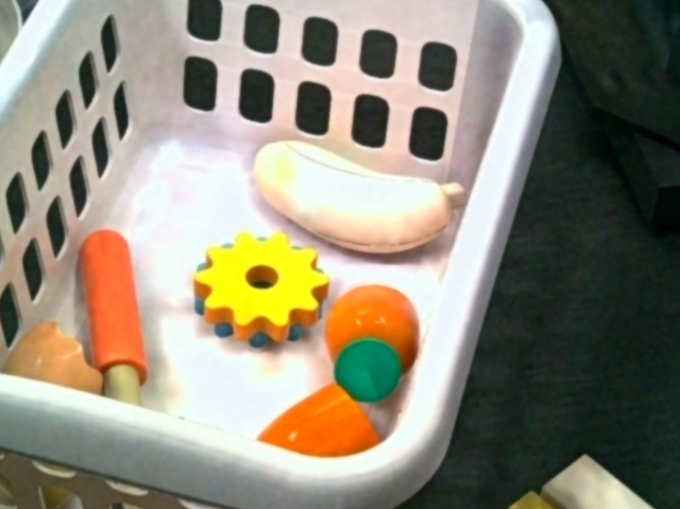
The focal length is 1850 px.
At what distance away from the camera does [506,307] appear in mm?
770

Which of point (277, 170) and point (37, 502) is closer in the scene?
point (37, 502)

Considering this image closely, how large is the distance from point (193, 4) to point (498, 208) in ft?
0.994

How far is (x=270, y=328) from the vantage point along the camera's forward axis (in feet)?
2.377

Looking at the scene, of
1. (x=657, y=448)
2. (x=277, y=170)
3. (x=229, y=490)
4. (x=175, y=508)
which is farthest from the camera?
(x=277, y=170)

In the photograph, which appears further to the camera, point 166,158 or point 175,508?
point 166,158

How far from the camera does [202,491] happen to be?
56.9 cm

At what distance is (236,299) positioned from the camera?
728mm

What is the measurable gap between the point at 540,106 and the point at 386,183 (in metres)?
0.092

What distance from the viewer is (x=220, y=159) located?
2.667 feet

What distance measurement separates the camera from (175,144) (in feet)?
2.678

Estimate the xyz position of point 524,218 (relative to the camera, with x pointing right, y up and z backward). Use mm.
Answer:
(81, 16, -808)

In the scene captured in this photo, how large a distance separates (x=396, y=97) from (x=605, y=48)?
0.381ft

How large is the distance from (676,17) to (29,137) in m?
0.293

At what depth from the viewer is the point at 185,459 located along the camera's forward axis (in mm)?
564

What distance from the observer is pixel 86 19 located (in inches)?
28.84

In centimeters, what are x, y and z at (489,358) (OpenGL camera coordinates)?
(6.1, -4.2, -74.9)
